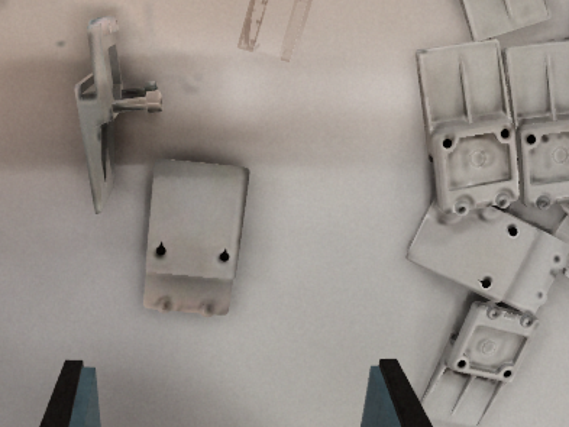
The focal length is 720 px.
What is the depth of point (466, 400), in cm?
41.4
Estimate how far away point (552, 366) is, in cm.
41.0
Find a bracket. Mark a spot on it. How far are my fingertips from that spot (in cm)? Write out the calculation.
Where the fingertips would meet: at (231, 414), depth ≈ 16.9 cm
Bracket: at (194, 236), depth ≈ 36.0 cm
Ahead = object depth - fingertip depth = 36.0 - 16.9 = 19.1 cm
Right of the fingertips ≈ -0.8 cm
Down from the fingertips ≈ -5.2 cm
Distance = √(ahead² + right² + down²) = √(19.1² + (-0.8)² + (-5.2)²) = 19.8 cm
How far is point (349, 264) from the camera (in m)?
0.382
